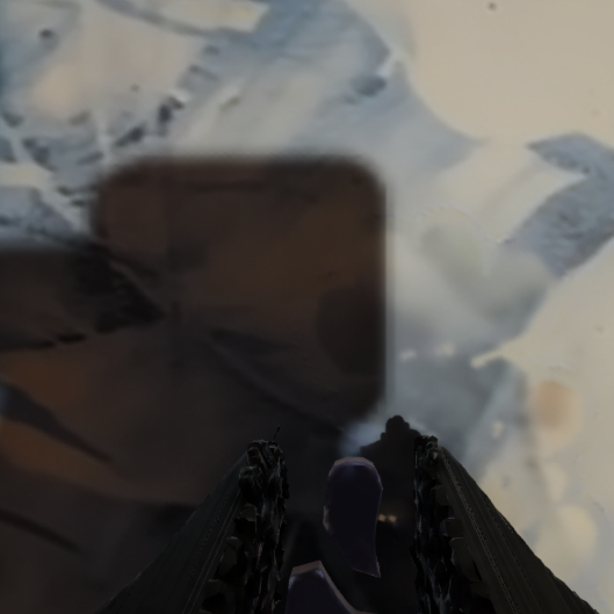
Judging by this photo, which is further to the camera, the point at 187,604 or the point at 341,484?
the point at 341,484

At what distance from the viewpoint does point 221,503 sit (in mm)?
77

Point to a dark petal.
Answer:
[344, 488]

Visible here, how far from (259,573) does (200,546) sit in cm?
1.5

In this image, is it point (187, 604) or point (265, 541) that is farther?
point (265, 541)

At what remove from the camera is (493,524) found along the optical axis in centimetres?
7.0

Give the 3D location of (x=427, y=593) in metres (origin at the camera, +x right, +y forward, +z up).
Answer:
(0.016, 0.084, -0.037)

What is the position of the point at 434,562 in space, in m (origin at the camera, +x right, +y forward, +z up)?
(0.016, 0.080, -0.032)

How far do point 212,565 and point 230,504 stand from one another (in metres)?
0.013

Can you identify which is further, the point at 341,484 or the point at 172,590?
the point at 341,484

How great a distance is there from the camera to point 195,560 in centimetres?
6.5

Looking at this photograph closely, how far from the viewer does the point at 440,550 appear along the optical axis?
0.244 ft

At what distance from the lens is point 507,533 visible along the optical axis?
6.8 cm

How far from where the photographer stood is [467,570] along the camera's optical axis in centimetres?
6.3

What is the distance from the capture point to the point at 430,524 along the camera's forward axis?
0.083 metres

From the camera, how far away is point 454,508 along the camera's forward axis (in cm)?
7.4
